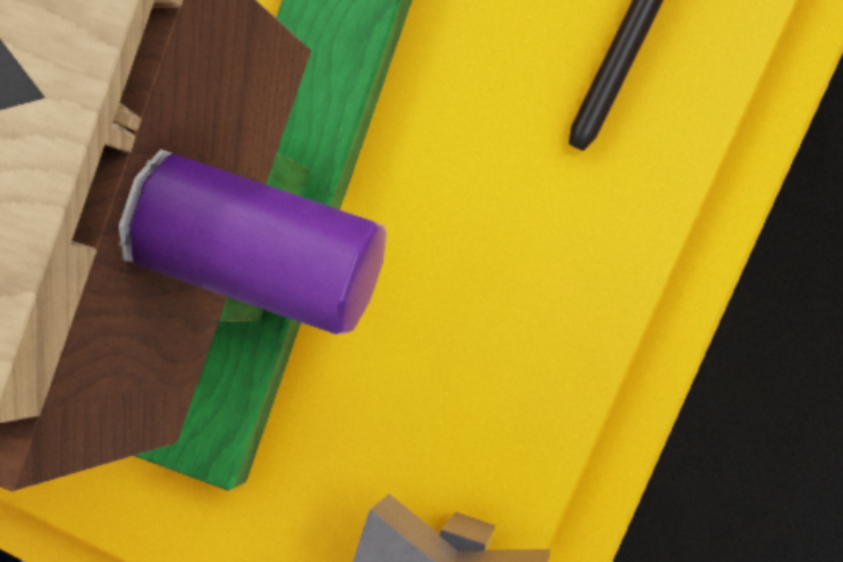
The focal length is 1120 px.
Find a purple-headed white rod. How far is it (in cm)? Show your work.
Pixel: (224, 244)
Endpoints: (136, 203), (375, 285)
Apparent span = √((375 - 136)² + (285 - 203)²) = 253 px
Real span ≈ 4.0 cm
Distance = focal length × real span / apparent span = 1120 × 4.0 / 253 = 17.7 cm
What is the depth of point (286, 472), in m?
0.319
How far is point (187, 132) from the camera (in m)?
0.189
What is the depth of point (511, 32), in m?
0.319
